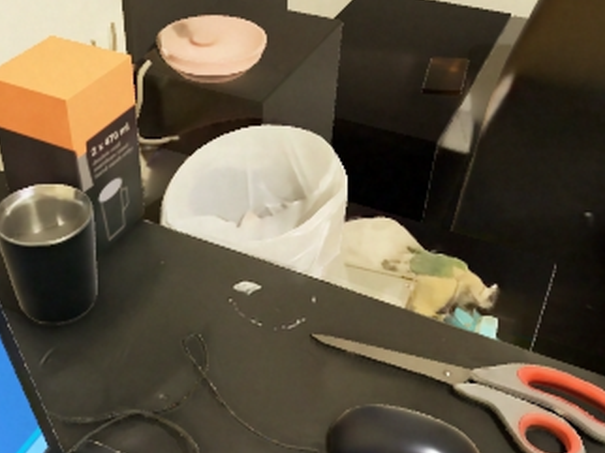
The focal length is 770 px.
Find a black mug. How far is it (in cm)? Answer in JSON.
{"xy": [34, 249], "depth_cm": 58.1}
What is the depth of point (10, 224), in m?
0.632
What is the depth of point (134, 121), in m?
0.692
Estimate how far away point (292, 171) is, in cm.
88.7
